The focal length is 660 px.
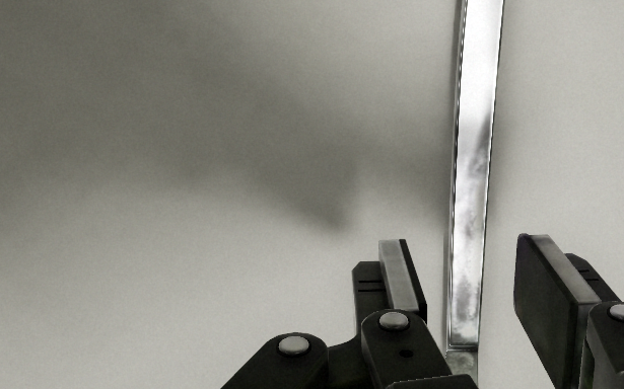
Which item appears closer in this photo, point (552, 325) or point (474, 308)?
point (552, 325)

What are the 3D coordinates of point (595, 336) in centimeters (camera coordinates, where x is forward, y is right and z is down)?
(11.5, 5.0, 2.5)

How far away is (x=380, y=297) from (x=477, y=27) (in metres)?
0.08

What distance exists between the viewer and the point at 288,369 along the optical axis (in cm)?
10.8

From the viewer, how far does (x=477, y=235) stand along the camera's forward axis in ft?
0.62

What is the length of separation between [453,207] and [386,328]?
77mm

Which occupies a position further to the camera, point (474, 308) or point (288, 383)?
point (474, 308)

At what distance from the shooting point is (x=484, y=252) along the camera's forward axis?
19.0 cm

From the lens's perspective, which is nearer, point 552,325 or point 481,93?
point 552,325

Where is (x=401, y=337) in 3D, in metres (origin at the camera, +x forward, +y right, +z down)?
(0.114, 0.016, 0.025)

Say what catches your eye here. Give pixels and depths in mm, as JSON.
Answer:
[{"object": "silver knife", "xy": [462, 322], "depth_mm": 198}]

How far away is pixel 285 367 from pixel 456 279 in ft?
0.32

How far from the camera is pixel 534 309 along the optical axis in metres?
0.15

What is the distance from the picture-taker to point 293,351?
11.1cm

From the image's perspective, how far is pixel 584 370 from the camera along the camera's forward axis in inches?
4.76

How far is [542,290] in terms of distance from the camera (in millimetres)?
143

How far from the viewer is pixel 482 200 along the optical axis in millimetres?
185
